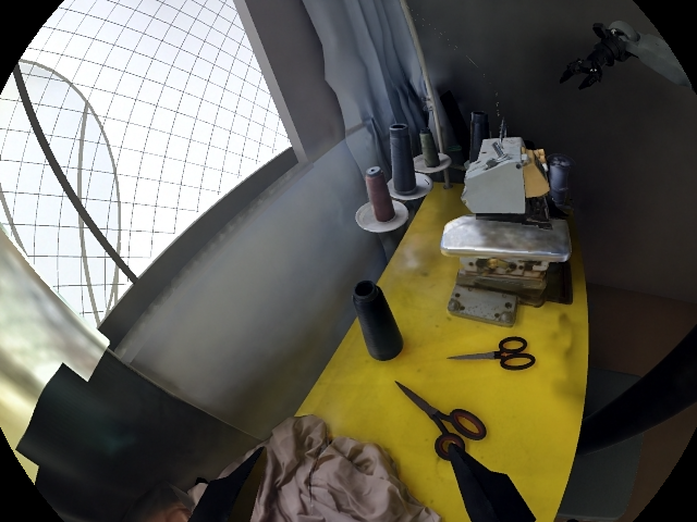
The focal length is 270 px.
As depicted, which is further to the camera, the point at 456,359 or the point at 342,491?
the point at 456,359

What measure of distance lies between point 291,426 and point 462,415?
0.297 m

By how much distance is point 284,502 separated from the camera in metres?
0.266

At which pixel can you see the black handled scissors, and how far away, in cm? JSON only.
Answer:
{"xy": [504, 365], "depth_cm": 38.5}

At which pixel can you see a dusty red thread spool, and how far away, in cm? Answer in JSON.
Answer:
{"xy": [373, 184], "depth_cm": 53.8}

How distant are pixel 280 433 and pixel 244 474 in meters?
0.399

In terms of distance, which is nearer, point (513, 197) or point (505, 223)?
point (513, 197)

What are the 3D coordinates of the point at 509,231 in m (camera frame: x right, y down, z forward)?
(0.282, -0.053, 0.407)

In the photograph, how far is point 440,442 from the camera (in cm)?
33.0

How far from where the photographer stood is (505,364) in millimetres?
385

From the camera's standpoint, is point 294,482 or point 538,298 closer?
point 294,482

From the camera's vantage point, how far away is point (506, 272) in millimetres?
438

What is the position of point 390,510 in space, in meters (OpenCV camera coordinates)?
(0.057, 0.341, 0.246)

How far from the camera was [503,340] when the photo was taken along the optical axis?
41.8 cm

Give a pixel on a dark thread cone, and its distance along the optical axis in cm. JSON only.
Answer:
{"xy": [376, 334], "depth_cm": 42.8}

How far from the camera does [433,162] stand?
2.261 feet

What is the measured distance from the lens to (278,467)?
32.6cm

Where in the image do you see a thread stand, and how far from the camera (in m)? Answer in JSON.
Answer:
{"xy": [373, 224], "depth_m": 0.606}

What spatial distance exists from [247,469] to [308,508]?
1.030ft

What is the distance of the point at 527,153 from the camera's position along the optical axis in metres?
0.335

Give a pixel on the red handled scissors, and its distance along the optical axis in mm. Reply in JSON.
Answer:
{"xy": [473, 419], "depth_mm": 338}

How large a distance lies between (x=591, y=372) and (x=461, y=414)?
78.8cm
